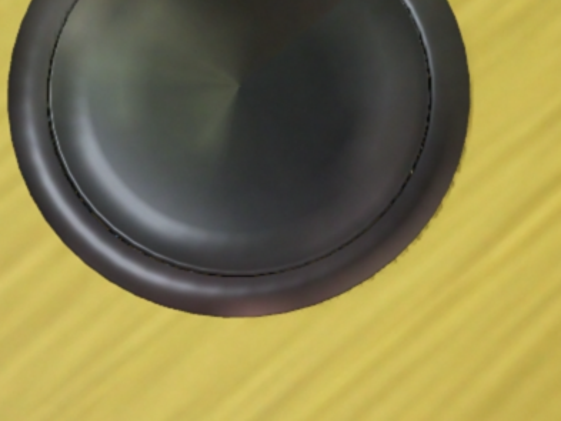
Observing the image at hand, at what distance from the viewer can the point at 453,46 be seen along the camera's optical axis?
0.516 metres

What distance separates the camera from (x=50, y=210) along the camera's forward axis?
509 mm

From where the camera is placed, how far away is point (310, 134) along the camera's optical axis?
1.674ft

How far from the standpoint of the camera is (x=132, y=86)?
51.2 centimetres

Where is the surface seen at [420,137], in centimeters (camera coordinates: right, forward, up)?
(1.8, 51.2, 1.0)

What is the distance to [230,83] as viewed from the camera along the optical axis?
1.679 feet

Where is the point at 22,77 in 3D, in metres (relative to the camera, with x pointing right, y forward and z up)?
(-0.034, 0.514, 0.017)

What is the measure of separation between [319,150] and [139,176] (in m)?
0.024

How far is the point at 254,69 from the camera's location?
512 millimetres

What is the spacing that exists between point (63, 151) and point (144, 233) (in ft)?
0.050

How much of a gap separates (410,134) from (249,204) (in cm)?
2.3

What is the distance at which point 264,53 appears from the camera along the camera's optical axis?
513 mm

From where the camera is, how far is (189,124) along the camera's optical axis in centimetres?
51.0

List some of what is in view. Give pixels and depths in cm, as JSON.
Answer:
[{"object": "black round disc", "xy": [367, 63], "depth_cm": 51.3}]
